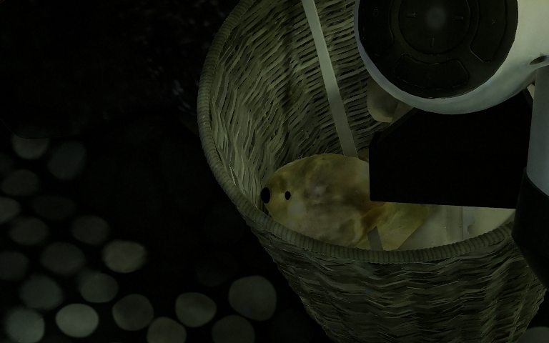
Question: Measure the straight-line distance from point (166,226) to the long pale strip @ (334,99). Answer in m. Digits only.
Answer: 0.245

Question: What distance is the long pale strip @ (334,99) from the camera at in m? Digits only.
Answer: 0.897

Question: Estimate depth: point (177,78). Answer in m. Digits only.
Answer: 1.062

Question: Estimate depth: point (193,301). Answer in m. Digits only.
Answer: 1.024

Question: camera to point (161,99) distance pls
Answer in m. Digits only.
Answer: 1.079

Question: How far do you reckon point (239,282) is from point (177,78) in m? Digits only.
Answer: 0.180

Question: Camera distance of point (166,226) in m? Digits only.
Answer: 1.076

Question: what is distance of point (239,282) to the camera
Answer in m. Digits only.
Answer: 1.040

